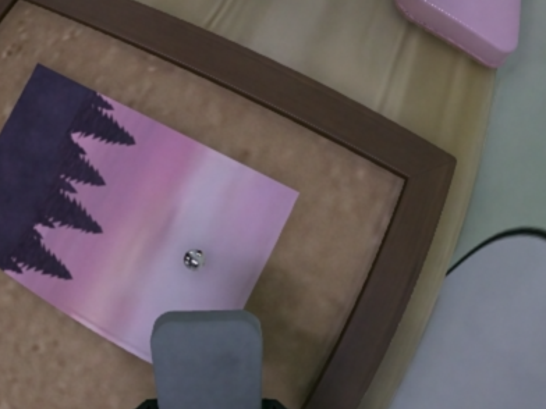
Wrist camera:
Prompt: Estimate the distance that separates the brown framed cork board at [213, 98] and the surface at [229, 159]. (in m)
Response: 0.033 m.

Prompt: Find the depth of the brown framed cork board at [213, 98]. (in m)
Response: 0.193 m.

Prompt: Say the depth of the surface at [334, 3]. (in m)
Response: 0.232 m.

